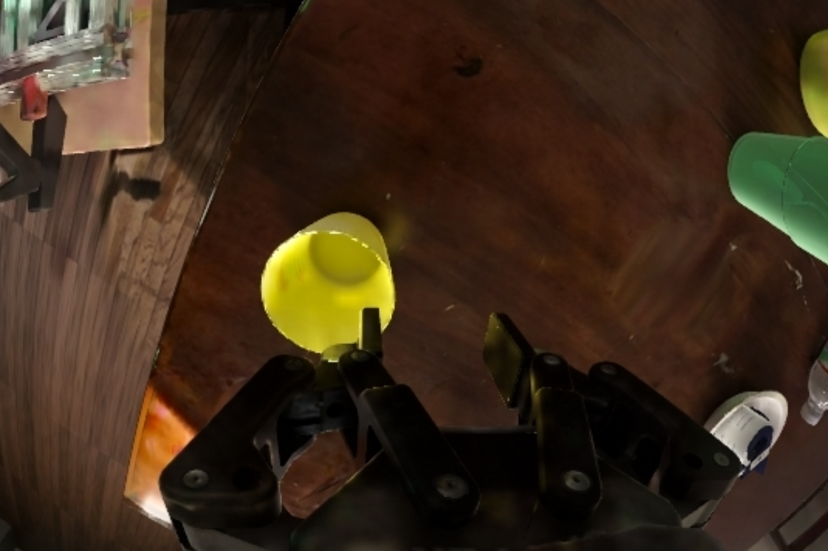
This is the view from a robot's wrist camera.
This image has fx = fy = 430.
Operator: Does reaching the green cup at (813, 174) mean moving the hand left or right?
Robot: Right.
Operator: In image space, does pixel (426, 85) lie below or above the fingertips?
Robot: Above.
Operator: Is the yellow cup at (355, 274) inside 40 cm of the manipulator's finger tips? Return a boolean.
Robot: True
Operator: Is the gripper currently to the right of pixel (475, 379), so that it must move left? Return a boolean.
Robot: False
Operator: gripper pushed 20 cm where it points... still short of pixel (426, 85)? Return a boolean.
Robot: False
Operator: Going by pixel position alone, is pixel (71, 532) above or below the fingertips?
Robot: Below.
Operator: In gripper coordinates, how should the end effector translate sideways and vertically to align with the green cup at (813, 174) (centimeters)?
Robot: Right by 24.4 cm / up by 9.2 cm.
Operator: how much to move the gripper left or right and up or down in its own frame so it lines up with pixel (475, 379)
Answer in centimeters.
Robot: Right by 6.9 cm / down by 12.2 cm.
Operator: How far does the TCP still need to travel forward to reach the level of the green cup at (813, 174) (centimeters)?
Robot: 1.7 cm.
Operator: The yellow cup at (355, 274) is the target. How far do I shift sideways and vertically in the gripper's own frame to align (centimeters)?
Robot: Left by 3.4 cm / down by 2.9 cm.
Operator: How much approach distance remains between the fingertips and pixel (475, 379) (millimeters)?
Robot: 151 mm.
